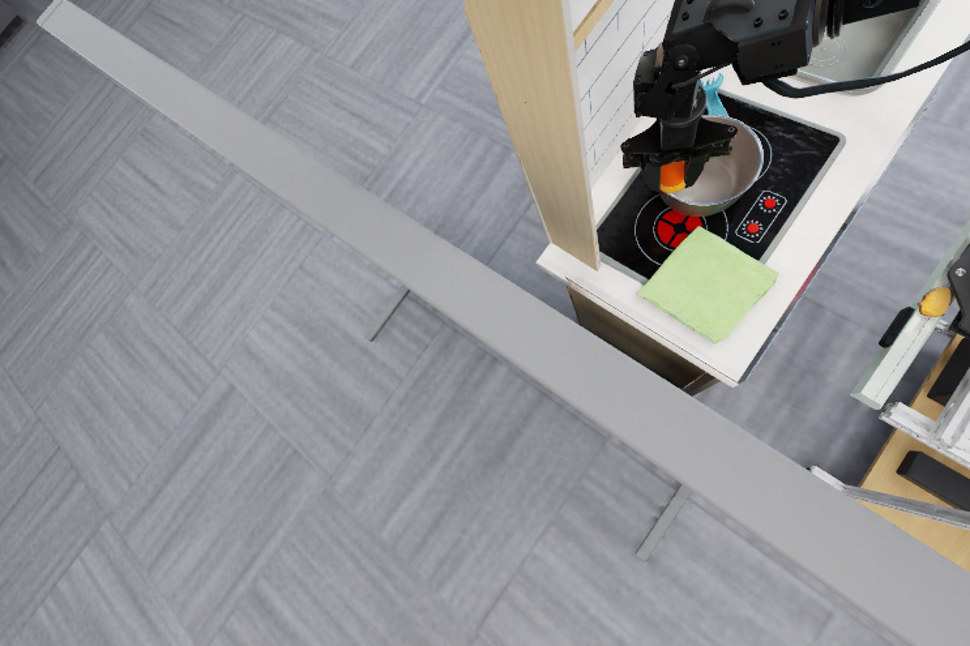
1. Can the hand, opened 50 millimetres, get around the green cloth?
No
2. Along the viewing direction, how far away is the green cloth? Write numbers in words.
Four hundred fifty millimetres
